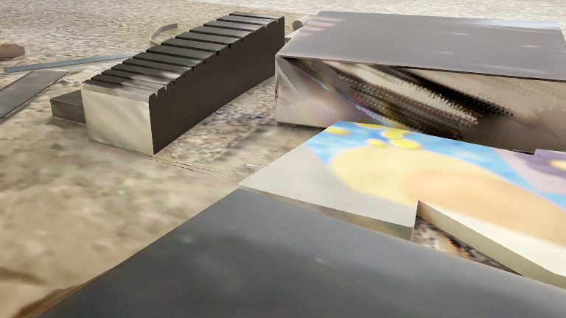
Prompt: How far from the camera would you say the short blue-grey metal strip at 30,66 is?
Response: Approximately 0.522 m

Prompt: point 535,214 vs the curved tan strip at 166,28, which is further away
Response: The curved tan strip at 166,28

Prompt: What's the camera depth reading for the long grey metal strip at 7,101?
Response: Approximately 0.425 m

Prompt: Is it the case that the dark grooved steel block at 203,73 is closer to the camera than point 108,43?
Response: Yep

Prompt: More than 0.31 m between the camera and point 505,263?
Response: Nope

